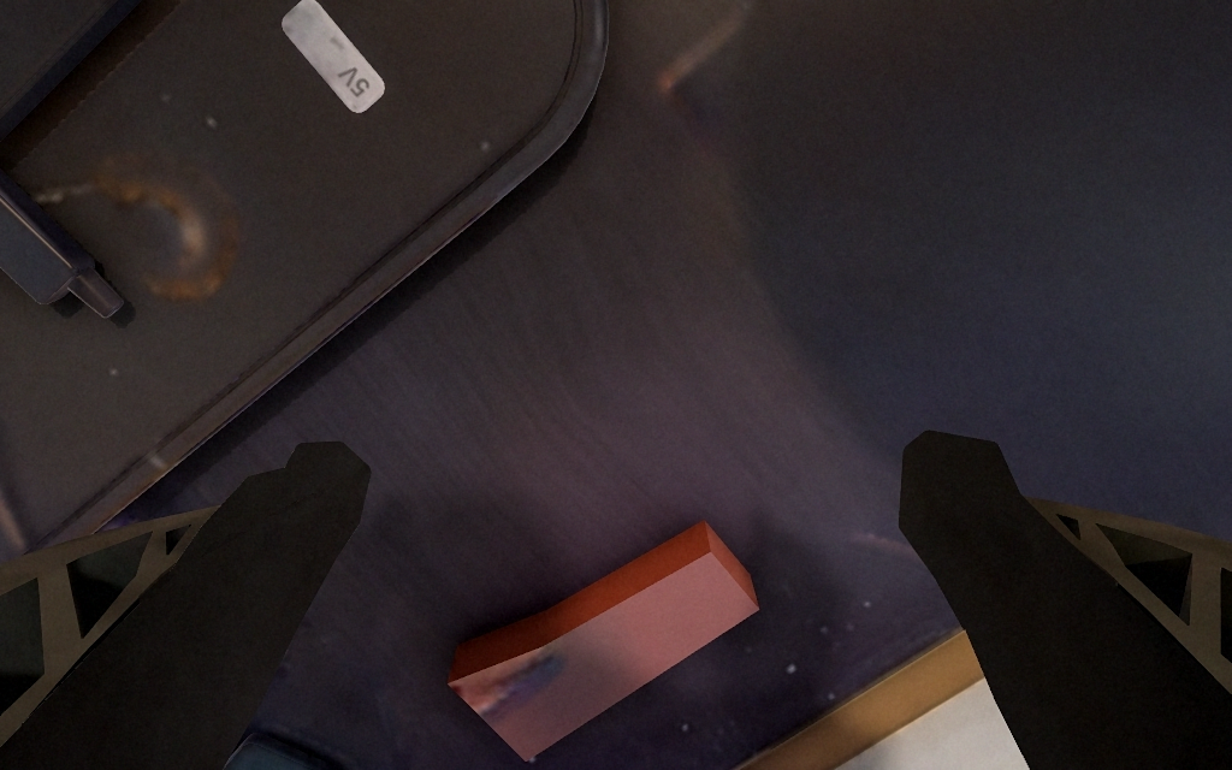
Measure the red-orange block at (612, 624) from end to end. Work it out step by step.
Actual size: about 7.0 cm
Edges: (476, 713), (729, 549)
Size in the image = sqrt((729 - 476)^2 + (713 - 549)^2) = 302 px
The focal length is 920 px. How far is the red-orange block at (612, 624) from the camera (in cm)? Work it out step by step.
Distance from the camera = focal length * actual size / size in the image = 920 * 7.0 / 302 = 21.3 cm
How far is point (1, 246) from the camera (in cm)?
16.1
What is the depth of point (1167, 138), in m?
0.187
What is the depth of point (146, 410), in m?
0.182
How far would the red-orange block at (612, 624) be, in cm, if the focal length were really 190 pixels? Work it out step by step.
Distance from the camera = focal length * actual size / size in the image = 190 * 7.0 / 302 = 4.4 cm
